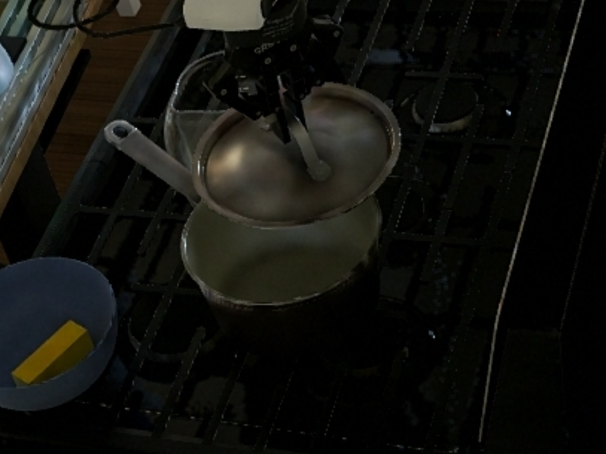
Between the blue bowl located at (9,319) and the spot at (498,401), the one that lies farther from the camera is the blue bowl located at (9,319).
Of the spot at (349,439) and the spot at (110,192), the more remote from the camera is the spot at (110,192).
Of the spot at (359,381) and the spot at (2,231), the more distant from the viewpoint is the spot at (2,231).
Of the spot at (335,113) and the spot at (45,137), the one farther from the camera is the spot at (45,137).
